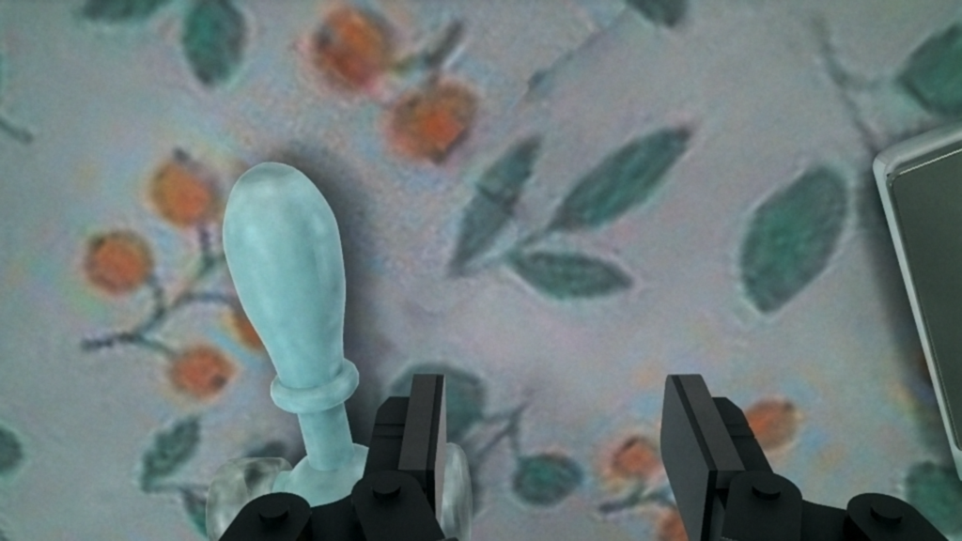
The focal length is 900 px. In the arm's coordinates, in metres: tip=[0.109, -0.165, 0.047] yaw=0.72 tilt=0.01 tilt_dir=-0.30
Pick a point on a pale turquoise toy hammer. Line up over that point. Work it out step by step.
Pale turquoise toy hammer: pixel (276, 254)
Spot straight below the gripper: (534, 270)
Offset right in the picture: about -0.069 m
Offset up in the picture: about 0.018 m
Picture right, in the arm's axes = (cos(yaw), sin(yaw)) = (cos(0.72), sin(0.72)) = (0.752, 0.659)
Picture up, in the arm's axes = (-sin(yaw), cos(yaw)) = (-0.659, 0.752)
Move = offset right * picture right + offset up * picture up = -0.069 * (0.752, 0.659) + 0.018 * (-0.659, 0.752) = (-0.064, -0.032) m
Target = tip + move = (0.109, -0.165) + (-0.064, -0.032) = (0.045, -0.197) m
Distance to move = sqrt((-0.064)^2 + (-0.032)^2) = 0.072 m
Lined up to begin with (within 0.02 m)? 0.072 >= 0.02, so no
